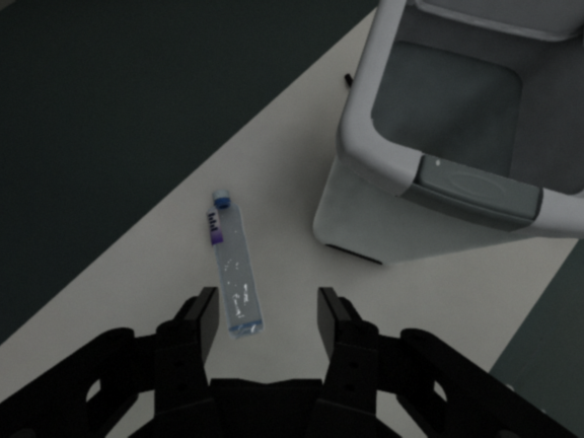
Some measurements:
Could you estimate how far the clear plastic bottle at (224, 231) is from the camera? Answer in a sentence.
The range from the camera to the clear plastic bottle at (224, 231) is 46.2 cm.
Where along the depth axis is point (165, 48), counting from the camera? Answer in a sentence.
The camera's distance to point (165, 48) comes out to 156.5 cm.
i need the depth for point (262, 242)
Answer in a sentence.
The distance between the lens and point (262, 242) is 51.1 cm.
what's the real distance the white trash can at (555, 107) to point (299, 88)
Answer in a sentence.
The real-world distance between the white trash can at (555, 107) and point (299, 88) is approximately 43.7 cm.
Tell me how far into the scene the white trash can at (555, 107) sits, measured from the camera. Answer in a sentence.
From the viewpoint of this photo, the white trash can at (555, 107) is 27.1 cm away.
